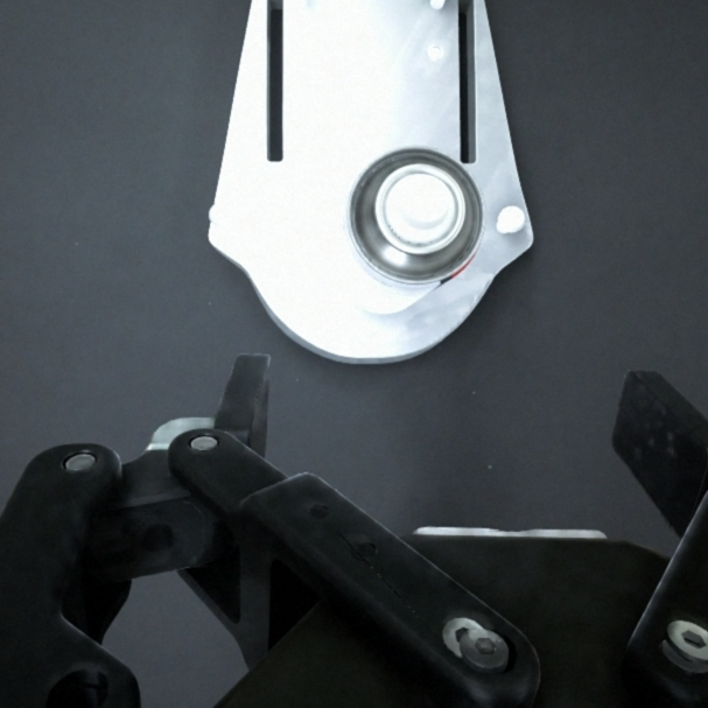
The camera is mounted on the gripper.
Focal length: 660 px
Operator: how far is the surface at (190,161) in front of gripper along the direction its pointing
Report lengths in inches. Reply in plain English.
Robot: About 10.2 in along the axis.
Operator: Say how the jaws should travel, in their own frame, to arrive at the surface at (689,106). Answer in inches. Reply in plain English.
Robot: Measured from the fingertips in the gripper frame, the surface at (689,106) lies 7.8 in to the right, 1.8 in up and 10.9 in forward.
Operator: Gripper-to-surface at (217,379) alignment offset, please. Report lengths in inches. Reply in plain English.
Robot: That's 3.8 in to the left and 4.1 in down.
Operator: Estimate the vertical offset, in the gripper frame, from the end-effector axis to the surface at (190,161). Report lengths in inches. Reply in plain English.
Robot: The gripper's vertical error to the surface at (190,161), expressed in its own frame, is 0.6 in up.
